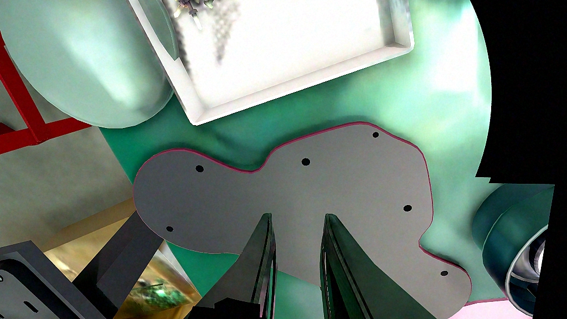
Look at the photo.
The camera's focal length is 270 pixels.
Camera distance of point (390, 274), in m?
~0.20 m.
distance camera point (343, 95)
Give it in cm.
~15 cm.
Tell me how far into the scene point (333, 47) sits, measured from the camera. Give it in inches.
~5 in.
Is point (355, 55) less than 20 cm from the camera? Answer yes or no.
Yes.
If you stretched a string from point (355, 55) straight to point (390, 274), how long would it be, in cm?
~16 cm.
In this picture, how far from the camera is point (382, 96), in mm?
~151 mm.
